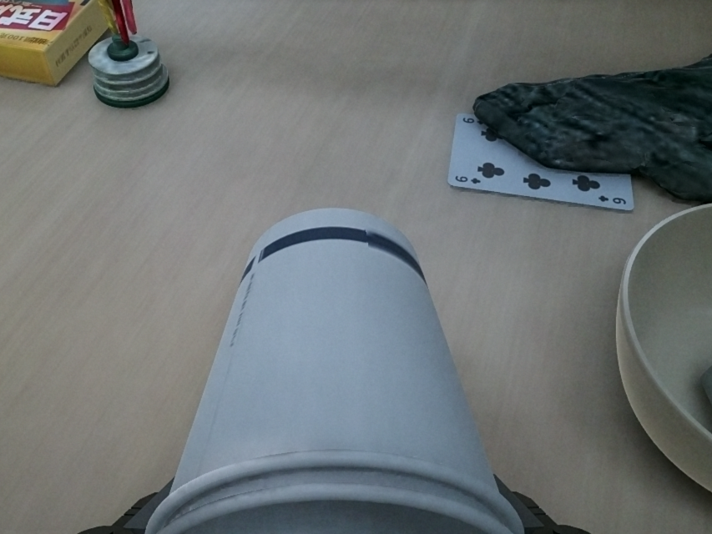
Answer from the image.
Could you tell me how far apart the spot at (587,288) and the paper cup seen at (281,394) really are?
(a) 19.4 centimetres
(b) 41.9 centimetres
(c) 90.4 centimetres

a

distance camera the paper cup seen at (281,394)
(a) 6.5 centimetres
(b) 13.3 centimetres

b

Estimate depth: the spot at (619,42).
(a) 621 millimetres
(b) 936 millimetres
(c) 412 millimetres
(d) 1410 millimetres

c

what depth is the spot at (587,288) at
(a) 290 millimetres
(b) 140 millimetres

a

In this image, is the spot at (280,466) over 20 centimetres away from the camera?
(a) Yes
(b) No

b

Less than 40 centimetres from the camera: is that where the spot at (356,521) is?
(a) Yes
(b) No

a

